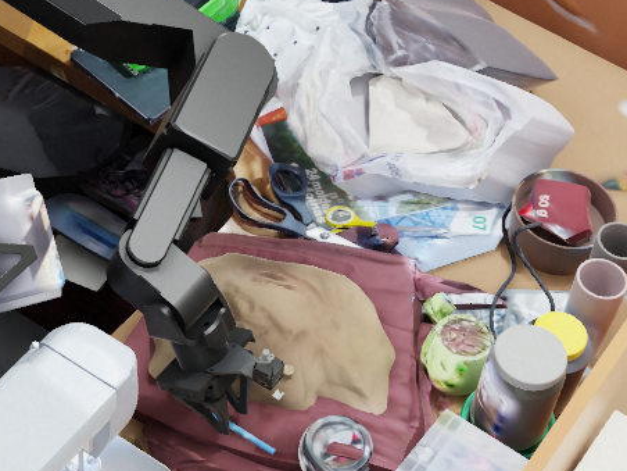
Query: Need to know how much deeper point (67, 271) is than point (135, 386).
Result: Around 0.80 meters deeper.
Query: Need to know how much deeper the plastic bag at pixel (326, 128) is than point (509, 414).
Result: Around 0.27 meters deeper.
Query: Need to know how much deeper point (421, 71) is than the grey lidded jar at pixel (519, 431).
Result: Around 0.26 meters deeper.
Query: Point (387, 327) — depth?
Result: Around 1.89 meters.
